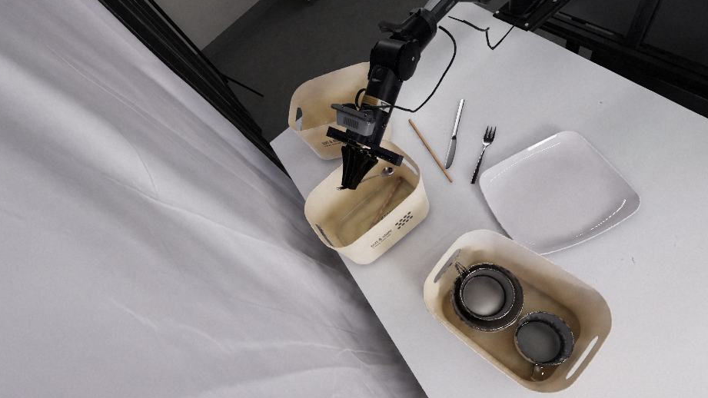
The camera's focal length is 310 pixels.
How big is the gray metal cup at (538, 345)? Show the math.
Real size: about 8.8 cm
Endpoints: (520, 354), (571, 330)
Apparent size = sqrt((571 - 520)^2 + (354 - 330)^2) = 56 px
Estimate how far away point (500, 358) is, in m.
0.576
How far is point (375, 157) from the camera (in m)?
0.578
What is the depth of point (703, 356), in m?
0.485
